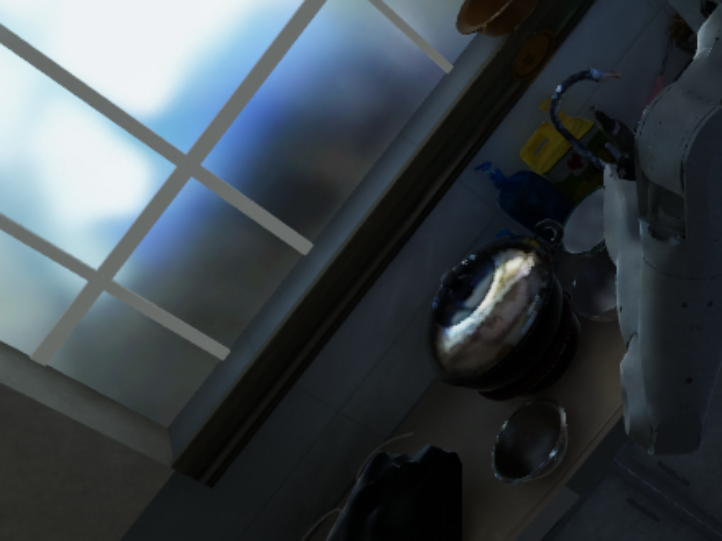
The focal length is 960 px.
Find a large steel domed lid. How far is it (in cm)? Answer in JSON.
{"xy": [492, 311], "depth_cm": 184.0}
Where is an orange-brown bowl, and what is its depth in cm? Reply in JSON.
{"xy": [490, 0], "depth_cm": 217.0}
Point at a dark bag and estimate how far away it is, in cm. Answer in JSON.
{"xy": [382, 520], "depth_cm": 194.3}
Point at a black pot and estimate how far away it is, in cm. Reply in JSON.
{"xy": [551, 336], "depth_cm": 188.9}
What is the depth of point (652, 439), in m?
1.309
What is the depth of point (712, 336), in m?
1.140
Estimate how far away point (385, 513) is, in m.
1.954
